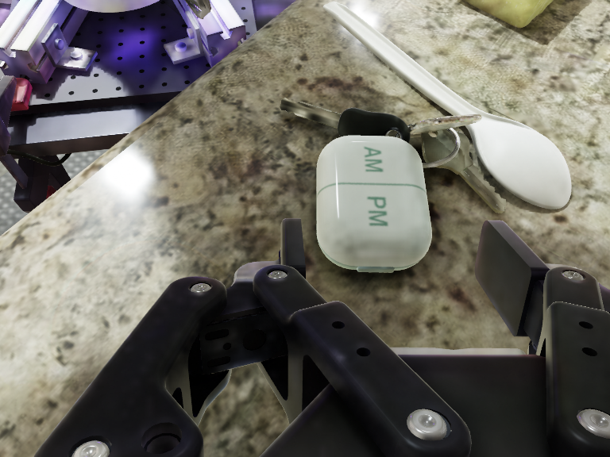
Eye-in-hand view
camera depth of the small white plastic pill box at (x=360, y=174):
19 cm
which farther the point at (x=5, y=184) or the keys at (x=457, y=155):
the point at (x=5, y=184)
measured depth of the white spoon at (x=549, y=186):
21 cm
